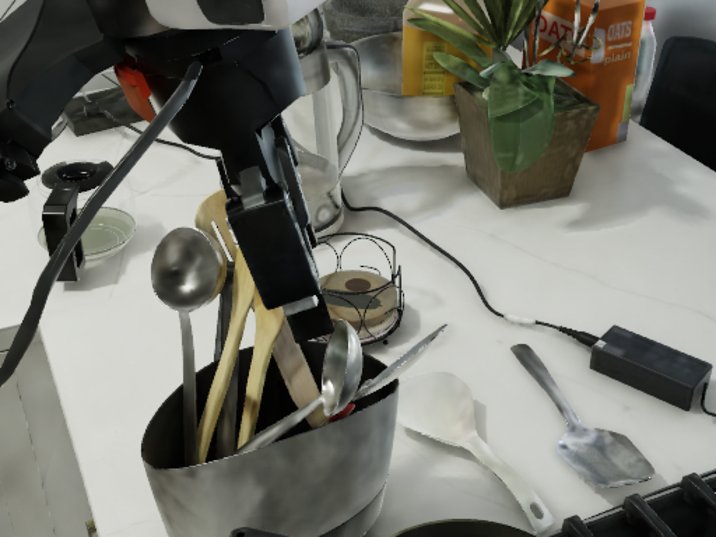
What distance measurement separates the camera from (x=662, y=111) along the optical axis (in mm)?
1796

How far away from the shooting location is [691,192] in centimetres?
134.5

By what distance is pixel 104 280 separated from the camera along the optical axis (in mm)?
1176

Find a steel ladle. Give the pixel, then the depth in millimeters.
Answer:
[343,372], 705 millimeters

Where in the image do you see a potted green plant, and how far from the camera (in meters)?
[533, 140], 1.179 meters

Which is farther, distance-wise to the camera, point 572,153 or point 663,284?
point 572,153

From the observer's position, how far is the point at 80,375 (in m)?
1.02

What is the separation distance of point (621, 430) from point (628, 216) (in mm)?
424

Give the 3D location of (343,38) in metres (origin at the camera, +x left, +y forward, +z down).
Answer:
(0.024, 1.630, -0.381)

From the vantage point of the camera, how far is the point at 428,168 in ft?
4.63

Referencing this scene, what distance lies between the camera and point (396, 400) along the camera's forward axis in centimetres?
79.4

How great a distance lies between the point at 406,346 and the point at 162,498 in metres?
0.39

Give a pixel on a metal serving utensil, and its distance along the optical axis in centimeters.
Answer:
(618,453), 91.0 centimeters

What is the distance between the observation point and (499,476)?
2.841 ft

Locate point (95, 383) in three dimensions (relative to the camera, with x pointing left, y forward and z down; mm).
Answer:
(270, 1013, 119)

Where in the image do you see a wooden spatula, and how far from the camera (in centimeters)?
(230, 350), 76.0 centimeters

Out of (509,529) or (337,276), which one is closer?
(509,529)

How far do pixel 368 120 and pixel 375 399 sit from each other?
68.0cm

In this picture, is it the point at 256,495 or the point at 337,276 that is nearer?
the point at 256,495

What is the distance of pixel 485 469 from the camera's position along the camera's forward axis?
35.61 inches

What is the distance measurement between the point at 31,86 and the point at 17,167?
0.04m
